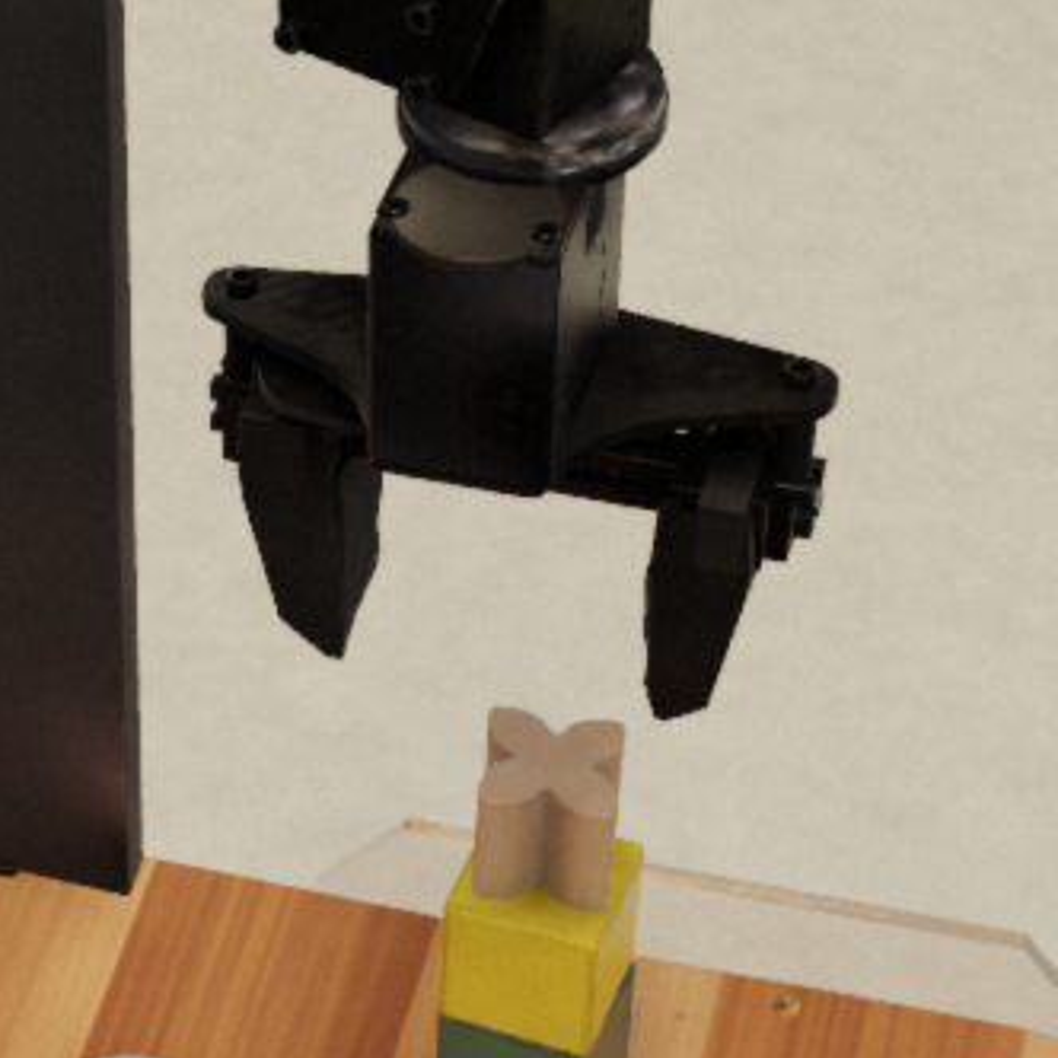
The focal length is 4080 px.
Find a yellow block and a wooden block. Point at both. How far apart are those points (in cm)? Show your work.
Yellow block: pixel (489, 976), depth ≈ 72.9 cm
Wooden block: pixel (540, 785), depth ≈ 70.6 cm
Gap across the image ≈ 3.5 cm
Depth gap = 72.9 − 70.6 = 2.3 cm
Straight-line distance = √(gap across the image² + depth gap²) = √(3.5² + 2.3²) = 4.2 cm
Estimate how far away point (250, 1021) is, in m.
0.82
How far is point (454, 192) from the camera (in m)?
0.59
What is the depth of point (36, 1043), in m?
0.82
